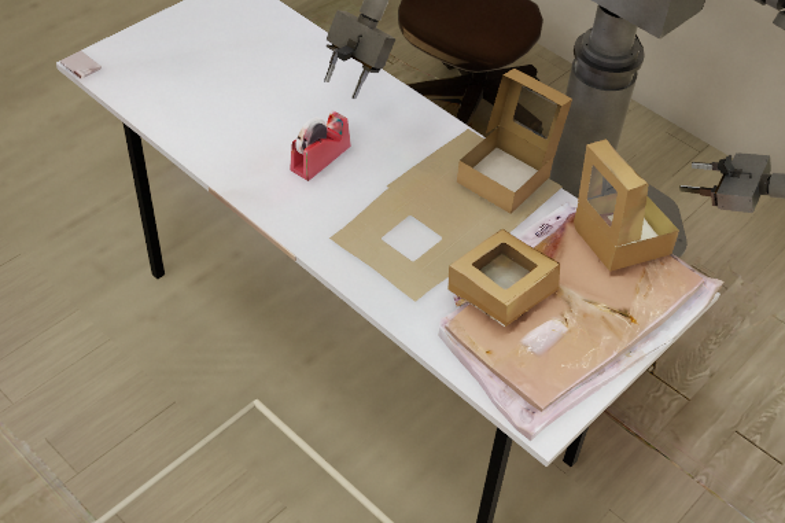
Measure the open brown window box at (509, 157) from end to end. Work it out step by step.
True size ≈ 28.9 cm
Edge pixels: (488, 200), (547, 85)
Size in the image = √((547 − 488)² + (200 − 85)²) = 129 px
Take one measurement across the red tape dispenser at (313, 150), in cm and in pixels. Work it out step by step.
True size ≈ 17.6 cm
Edge pixels: (290, 170), (348, 122)
Size in the image = √((348 − 290)² + (170 − 122)²) = 75 px
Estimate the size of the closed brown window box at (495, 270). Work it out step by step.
True size ≈ 17.9 cm
Edge pixels: (467, 252), (540, 300)
Size in the image = √((540 − 467)² + (300 − 252)²) = 87 px
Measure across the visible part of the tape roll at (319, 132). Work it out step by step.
True size ≈ 8.1 cm
Edge pixels: (296, 144), (325, 123)
Size in the image = √((325 − 296)² + (144 − 123)²) = 36 px
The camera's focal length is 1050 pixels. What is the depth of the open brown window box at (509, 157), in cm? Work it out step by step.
Depth = focal length × true size ÷ size in the image = 1050 × 28.9 ÷ 129 = 235.2 cm
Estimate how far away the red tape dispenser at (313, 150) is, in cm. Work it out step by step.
Depth = focal length × true size ÷ size in the image = 1050 × 17.6 ÷ 75 = 246.4 cm
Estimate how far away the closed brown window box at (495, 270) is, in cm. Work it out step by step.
Depth = focal length × true size ÷ size in the image = 1050 × 17.9 ÷ 87 = 216.0 cm
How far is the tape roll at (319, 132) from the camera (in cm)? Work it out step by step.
Depth = focal length × true size ÷ size in the image = 1050 × 8.1 ÷ 36 = 236.2 cm
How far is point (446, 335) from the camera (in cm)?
212.6
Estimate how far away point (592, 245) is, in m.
2.277
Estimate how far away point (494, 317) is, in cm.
212.6
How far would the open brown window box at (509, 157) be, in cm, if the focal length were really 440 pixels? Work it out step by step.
Depth = focal length × true size ÷ size in the image = 440 × 28.9 ÷ 129 = 98.6 cm
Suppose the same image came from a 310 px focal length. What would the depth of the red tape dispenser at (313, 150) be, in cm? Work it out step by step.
Depth = focal length × true size ÷ size in the image = 310 × 17.6 ÷ 75 = 72.7 cm
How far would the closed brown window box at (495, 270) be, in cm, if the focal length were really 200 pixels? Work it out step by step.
Depth = focal length × true size ÷ size in the image = 200 × 17.9 ÷ 87 = 41.1 cm
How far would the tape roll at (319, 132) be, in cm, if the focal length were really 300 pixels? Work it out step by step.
Depth = focal length × true size ÷ size in the image = 300 × 8.1 ÷ 36 = 67.5 cm
